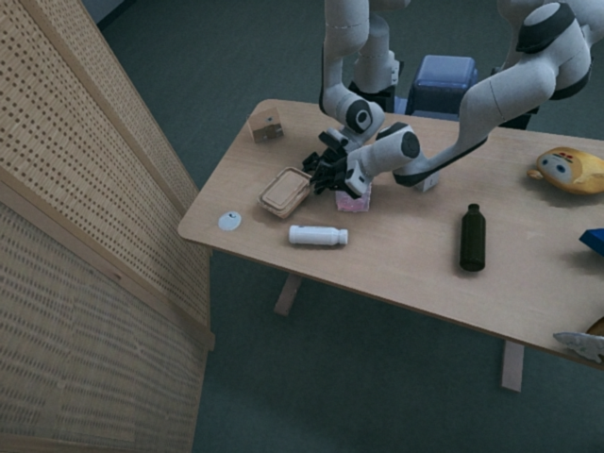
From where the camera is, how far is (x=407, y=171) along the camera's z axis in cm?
99.4

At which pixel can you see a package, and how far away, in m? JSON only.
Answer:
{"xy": [265, 122], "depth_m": 1.327}

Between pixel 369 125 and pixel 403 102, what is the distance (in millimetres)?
919

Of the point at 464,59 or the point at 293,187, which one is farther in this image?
the point at 464,59

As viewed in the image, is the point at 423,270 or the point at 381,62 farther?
the point at 381,62

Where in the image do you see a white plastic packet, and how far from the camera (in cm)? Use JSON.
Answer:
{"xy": [585, 343], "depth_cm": 76.2}

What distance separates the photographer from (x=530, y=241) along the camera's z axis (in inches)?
38.61

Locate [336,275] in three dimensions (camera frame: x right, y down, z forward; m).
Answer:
(0.097, 0.136, 1.022)

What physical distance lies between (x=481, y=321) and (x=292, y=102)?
1070 millimetres

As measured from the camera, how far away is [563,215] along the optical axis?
1006 millimetres

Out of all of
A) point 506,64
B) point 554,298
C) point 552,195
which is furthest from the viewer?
point 506,64

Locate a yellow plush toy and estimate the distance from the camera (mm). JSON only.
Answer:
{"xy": [577, 169], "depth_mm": 989}

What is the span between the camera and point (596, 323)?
796mm

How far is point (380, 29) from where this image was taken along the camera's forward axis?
124.2 centimetres

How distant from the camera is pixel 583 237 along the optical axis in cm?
89.3

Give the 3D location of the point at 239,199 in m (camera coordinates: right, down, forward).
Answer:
(-0.214, -0.092, 1.243)

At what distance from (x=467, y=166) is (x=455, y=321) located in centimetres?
51.6

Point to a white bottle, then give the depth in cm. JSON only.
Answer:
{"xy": [304, 235], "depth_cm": 105.9}

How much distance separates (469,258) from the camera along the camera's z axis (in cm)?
92.0

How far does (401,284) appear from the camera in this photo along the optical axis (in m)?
0.97

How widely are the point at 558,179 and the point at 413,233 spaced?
1.340 ft
